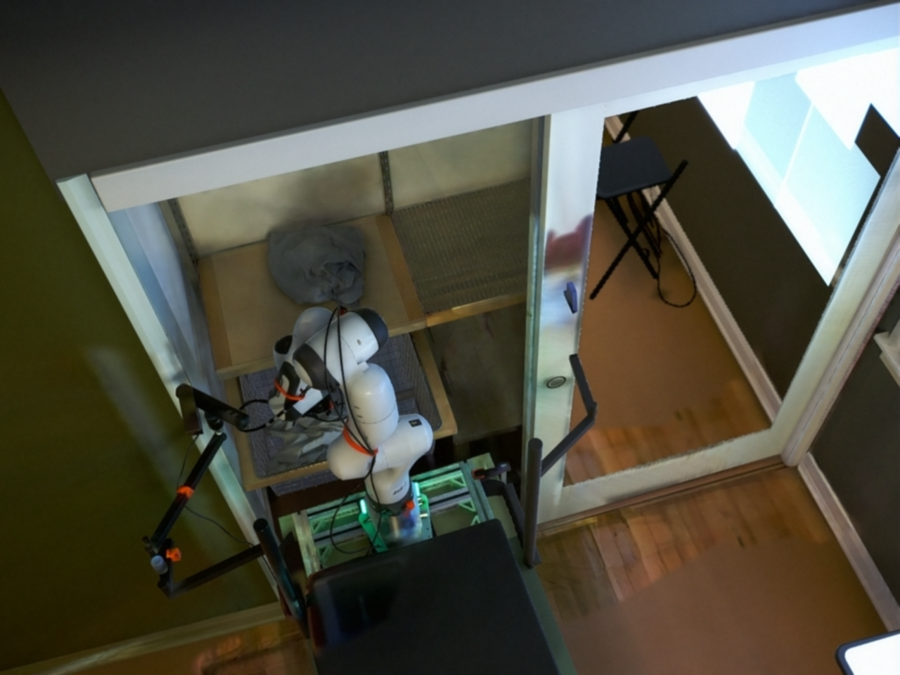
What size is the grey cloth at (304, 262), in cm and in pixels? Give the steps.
Real size ≈ 30.1 cm
Edges: (267, 259), (364, 268)
Size in pixels = √((364 − 267)² + (268 − 259)²) = 97 px
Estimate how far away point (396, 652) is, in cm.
221.9
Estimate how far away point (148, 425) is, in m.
2.261
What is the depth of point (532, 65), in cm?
171.1
